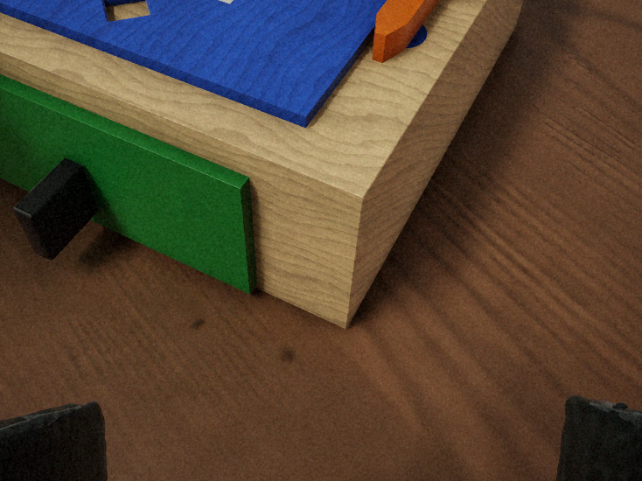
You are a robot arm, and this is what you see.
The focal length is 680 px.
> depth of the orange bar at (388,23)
0.236 m
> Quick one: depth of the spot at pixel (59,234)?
0.259 m
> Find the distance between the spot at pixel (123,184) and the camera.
0.254 m
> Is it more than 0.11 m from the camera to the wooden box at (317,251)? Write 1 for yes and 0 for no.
1
